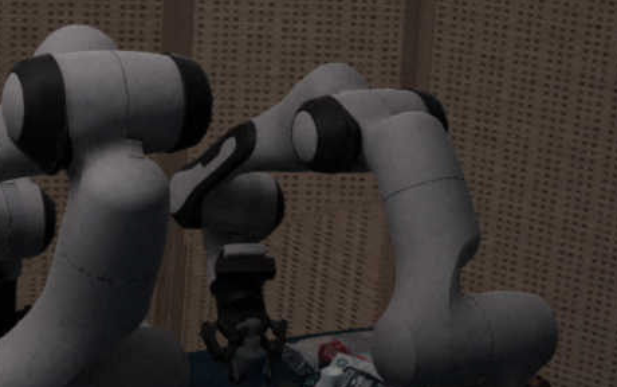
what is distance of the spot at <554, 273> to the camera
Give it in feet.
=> 10.8
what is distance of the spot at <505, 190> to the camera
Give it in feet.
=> 10.9
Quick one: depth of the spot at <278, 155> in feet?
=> 7.3
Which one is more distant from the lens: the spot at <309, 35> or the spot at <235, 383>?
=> spot at <309, 35>
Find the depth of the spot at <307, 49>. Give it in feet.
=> 10.9
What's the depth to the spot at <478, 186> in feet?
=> 11.0
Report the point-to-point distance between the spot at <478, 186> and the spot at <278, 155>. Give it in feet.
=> 3.9
